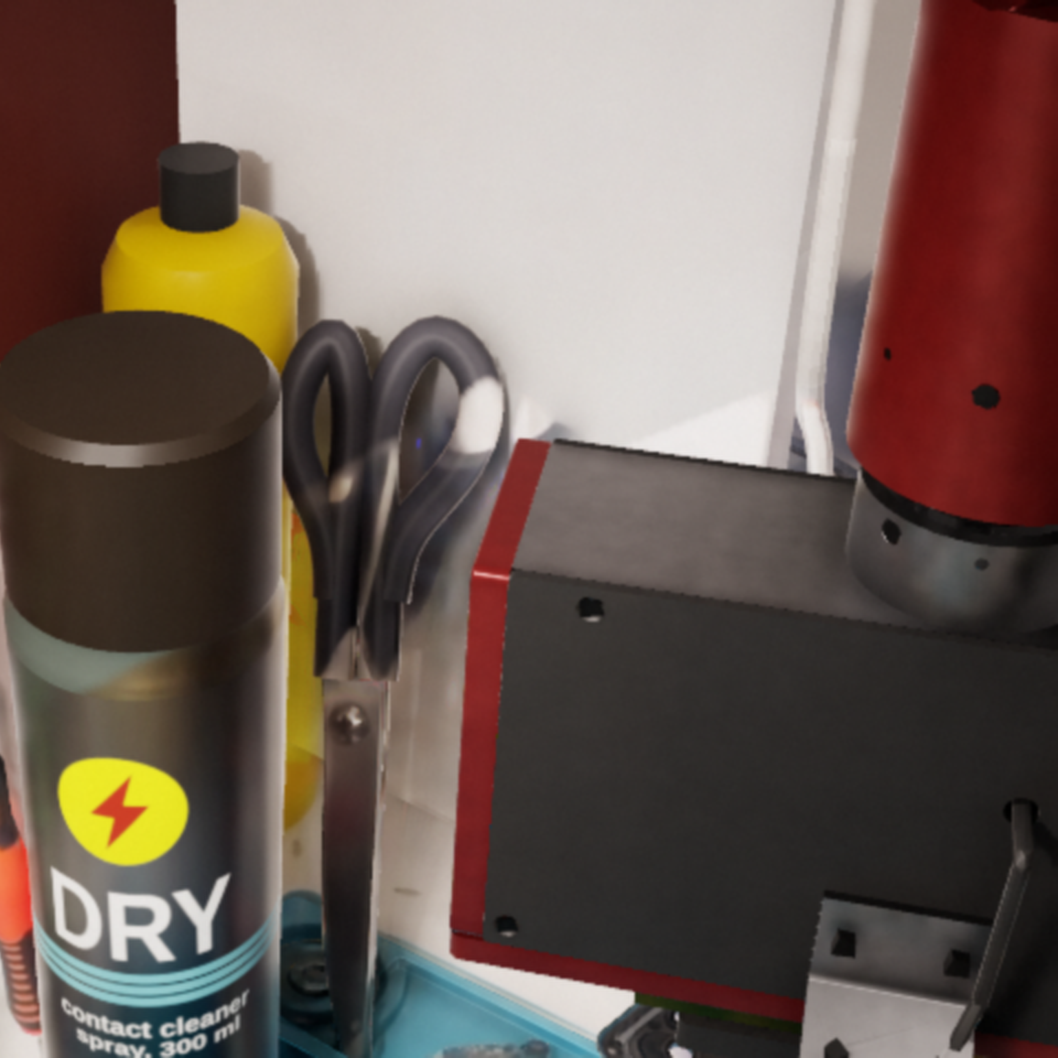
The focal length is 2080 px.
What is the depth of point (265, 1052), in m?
0.459
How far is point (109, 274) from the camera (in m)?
0.519
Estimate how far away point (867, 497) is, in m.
0.315
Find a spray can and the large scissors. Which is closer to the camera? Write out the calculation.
Spray can: pixel (124, 869), depth ≈ 40.6 cm
Large scissors: pixel (384, 547), depth ≈ 52.2 cm
Depths: 40.6 < 52.2
Closer: spray can
